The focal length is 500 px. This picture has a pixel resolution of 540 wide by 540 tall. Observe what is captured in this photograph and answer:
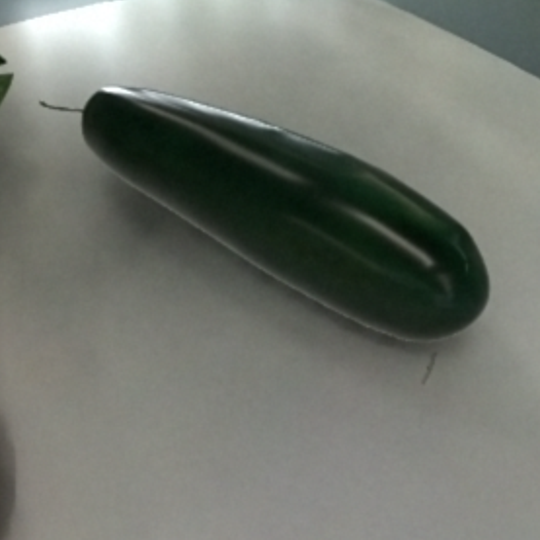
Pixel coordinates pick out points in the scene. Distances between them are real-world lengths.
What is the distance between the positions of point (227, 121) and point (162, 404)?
0.087 m

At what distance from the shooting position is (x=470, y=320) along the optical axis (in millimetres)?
119

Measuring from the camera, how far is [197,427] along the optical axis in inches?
4.95

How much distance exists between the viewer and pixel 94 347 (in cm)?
14.3

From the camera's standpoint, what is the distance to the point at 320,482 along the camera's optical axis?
0.115 metres

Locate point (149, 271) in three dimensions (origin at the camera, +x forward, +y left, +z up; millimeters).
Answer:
(163, 40, -2)

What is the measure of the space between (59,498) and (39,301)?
0.067 m

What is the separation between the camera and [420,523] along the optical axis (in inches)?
4.14

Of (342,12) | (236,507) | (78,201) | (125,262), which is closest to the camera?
(236,507)

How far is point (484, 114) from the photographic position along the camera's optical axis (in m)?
0.230

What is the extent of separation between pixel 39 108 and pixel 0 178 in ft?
0.211

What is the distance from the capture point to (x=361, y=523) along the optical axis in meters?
0.107

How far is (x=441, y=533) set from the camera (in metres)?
0.103

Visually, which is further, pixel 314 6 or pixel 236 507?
pixel 314 6

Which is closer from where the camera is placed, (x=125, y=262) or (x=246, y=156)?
(x=246, y=156)

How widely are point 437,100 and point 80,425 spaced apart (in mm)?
223

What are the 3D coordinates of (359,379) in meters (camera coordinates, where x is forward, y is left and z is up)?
(0.134, -0.024, -0.031)
